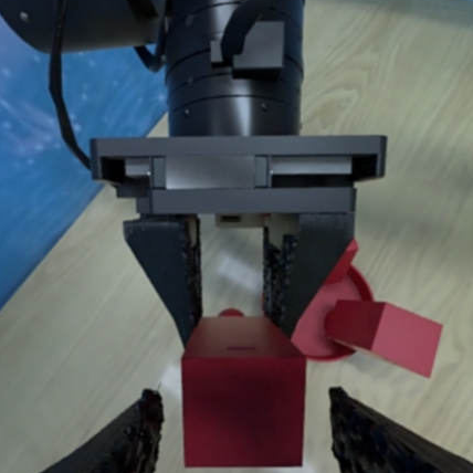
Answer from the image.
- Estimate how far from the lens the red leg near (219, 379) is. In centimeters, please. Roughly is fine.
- From where the picture was taken, the red leg near (219, 379) is about 7 centimeters away.
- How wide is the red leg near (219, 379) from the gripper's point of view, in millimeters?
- A gripper closing on the red leg near (219, 379) needs an opening of about 35 millimeters.
